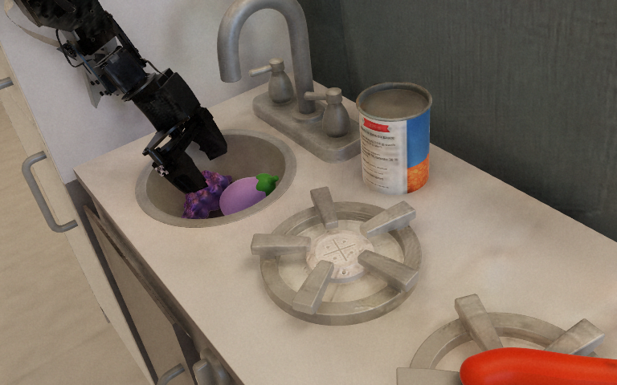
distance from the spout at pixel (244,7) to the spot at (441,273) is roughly 28.4 cm
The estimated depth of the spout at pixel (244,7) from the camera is 53.6 cm.
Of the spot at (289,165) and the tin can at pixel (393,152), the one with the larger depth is the spot at (289,165).
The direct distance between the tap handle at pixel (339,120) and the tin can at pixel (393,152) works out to 9.3 cm.
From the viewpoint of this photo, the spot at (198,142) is 62.4 cm away.
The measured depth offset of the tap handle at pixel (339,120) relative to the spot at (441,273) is 12.6 cm.
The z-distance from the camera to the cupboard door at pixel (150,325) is 65.6 cm.
